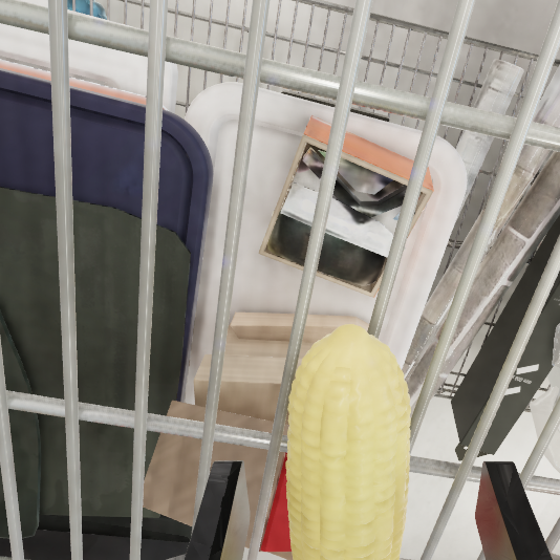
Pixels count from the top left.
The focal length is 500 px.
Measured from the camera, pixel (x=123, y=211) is 497 millimetres away.
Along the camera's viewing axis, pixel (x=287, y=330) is 581 millimetres out.
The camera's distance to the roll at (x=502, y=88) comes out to 585 millimetres.
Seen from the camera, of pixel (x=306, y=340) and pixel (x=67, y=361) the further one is pixel (x=306, y=340).
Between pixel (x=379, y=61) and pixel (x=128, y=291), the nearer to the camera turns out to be pixel (x=128, y=291).
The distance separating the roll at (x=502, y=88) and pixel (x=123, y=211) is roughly 451 millimetres.
